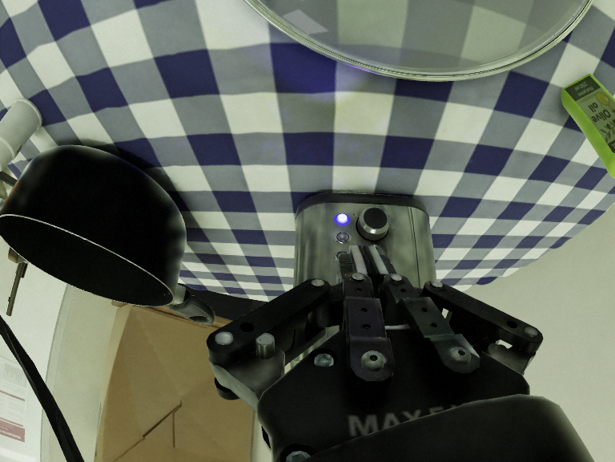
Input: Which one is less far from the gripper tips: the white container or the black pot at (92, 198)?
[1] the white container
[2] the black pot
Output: 2
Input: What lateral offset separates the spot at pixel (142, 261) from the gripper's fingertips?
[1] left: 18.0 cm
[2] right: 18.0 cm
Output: 1
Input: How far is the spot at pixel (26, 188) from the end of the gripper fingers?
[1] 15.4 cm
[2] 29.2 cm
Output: 2
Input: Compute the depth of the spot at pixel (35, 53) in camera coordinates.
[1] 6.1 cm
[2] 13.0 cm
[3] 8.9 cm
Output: 2
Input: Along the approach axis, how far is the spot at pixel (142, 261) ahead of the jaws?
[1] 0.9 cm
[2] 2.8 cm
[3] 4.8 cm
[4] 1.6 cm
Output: 3
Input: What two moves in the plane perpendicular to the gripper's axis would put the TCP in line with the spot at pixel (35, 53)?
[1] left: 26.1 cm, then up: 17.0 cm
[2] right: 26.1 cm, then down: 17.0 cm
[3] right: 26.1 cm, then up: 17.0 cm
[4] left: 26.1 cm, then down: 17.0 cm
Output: 1
